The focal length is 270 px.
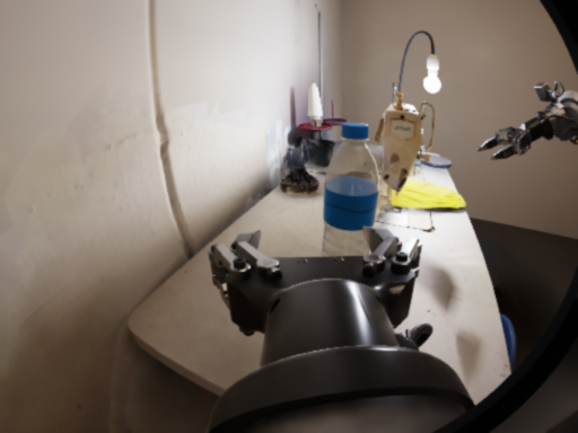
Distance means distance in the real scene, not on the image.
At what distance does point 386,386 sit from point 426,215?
2.002 feet

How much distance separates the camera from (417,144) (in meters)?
0.489

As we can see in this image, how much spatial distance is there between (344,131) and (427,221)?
37.8 centimetres

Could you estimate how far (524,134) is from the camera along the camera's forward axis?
41.6cm

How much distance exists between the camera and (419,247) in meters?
0.154

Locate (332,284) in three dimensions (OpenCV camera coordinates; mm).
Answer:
(15, 24, 92)

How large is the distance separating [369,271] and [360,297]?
36mm

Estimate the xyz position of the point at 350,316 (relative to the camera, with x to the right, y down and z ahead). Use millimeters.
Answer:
(18, 29, 73)

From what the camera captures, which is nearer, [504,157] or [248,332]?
[248,332]

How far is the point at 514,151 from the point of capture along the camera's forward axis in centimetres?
43.3

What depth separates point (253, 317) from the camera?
11.3cm

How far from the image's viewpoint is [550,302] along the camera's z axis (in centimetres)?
110.8

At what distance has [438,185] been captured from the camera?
28.78 inches

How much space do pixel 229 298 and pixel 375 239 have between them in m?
0.115

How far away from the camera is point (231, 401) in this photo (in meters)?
0.044

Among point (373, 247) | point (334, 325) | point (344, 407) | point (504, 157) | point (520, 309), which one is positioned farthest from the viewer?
point (520, 309)

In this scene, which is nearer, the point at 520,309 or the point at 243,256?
the point at 243,256
